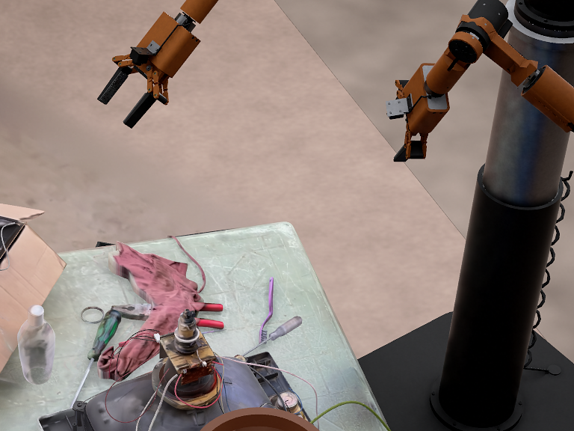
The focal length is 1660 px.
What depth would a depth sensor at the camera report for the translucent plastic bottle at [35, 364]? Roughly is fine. Roughly 2.9m.
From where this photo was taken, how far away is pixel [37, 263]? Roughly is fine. 3.0m or so.
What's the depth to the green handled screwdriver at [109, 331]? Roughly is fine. About 3.0m.
